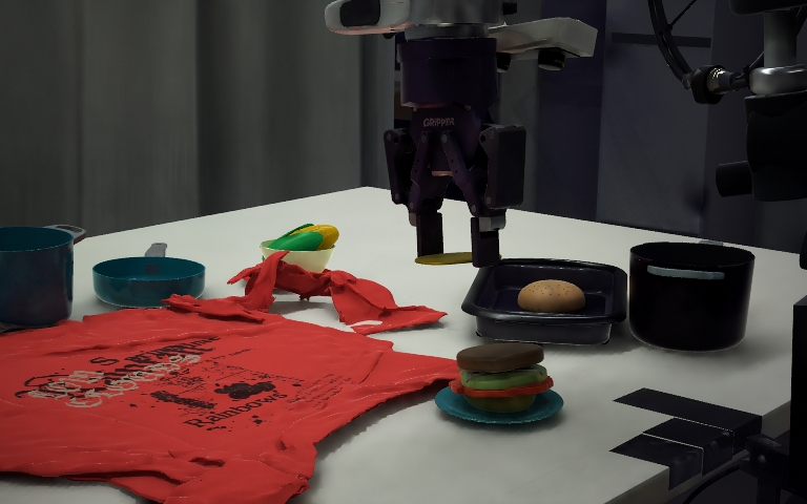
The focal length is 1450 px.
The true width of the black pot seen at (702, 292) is 0.11 m.
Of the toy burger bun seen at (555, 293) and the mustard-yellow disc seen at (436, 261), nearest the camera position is the mustard-yellow disc.
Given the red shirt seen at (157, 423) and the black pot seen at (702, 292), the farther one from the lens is the black pot.
